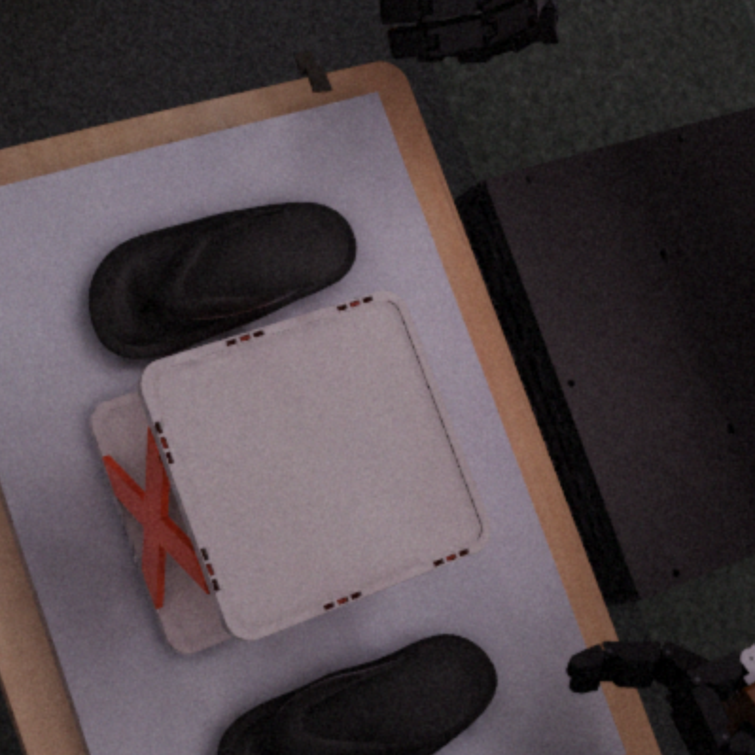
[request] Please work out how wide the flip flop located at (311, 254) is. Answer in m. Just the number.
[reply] 0.11
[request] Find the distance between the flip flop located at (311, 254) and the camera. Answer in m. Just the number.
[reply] 1.62
